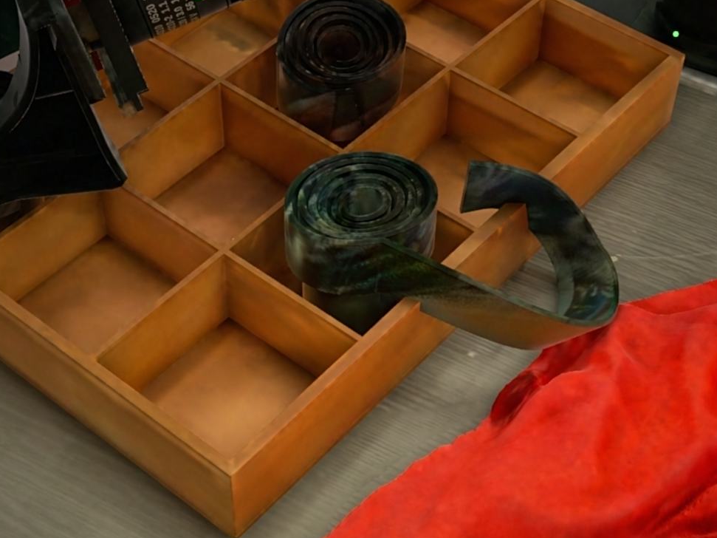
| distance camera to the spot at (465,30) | 84 cm |
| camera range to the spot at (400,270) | 63 cm |
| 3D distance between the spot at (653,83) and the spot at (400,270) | 20 cm |
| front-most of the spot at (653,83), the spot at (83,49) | the spot at (83,49) |
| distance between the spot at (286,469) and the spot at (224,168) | 21 cm |
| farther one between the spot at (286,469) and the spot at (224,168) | the spot at (224,168) |
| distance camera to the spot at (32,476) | 63 cm |
